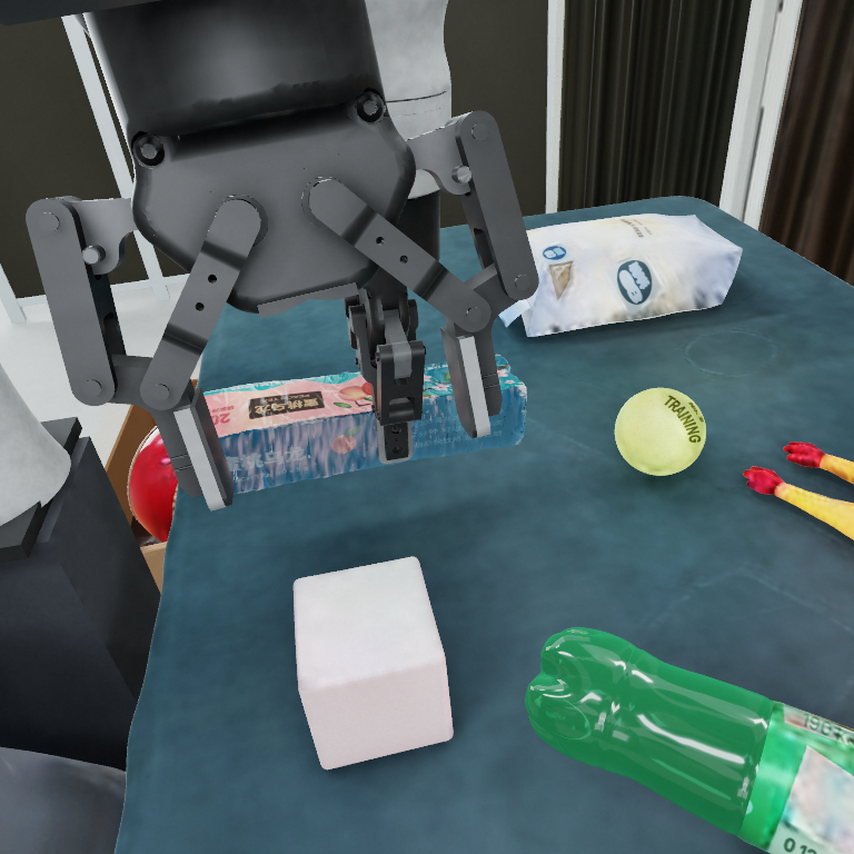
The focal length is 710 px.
From the image, the width of the yellow tennis ball is estimated at 2.5 inches.
In terms of distance to the camera, between the pale pink cube block and the white tissue pack the larger belongs to the white tissue pack.
Measured in 3D, the distance from the pale pink cube block at [395, 685] to the yellow tennis ball at [657, 434] is 10.5 inches.
The breadth of the pale pink cube block is about 2.8 inches.
Of the yellow tennis ball and the green plastic bottle, the one sitting further away is the yellow tennis ball.
